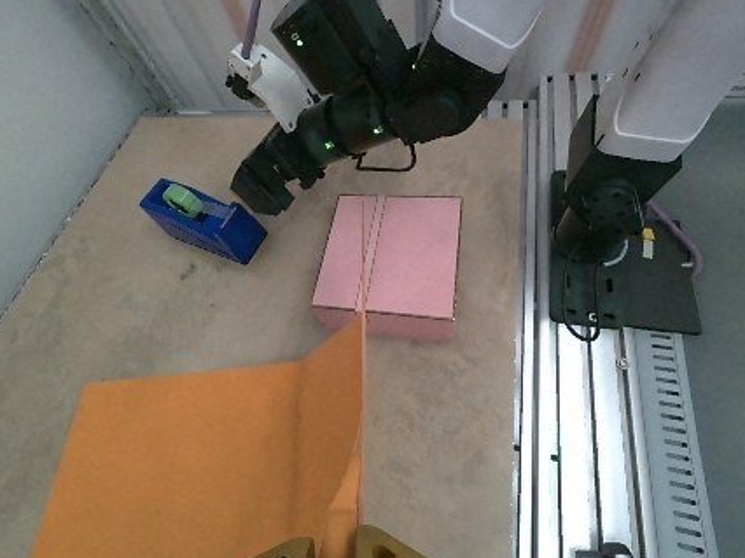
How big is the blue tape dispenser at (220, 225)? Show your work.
Physical size ~ 16.2 cm
Edges: (145, 197), (262, 242)
Size in the image = sqrt((262 - 145)**2 + (242 - 197)**2) = 125 px
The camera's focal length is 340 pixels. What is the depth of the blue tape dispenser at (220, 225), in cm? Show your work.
Distance from the camera = focal length * physical size / size in the image = 340 * 16.2 / 125 = 44.1 cm
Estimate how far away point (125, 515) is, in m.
0.349
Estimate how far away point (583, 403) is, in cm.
32.4
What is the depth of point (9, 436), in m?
0.413
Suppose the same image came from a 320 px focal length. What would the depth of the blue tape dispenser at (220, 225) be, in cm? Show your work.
Distance from the camera = focal length * physical size / size in the image = 320 * 16.2 / 125 = 41.5 cm
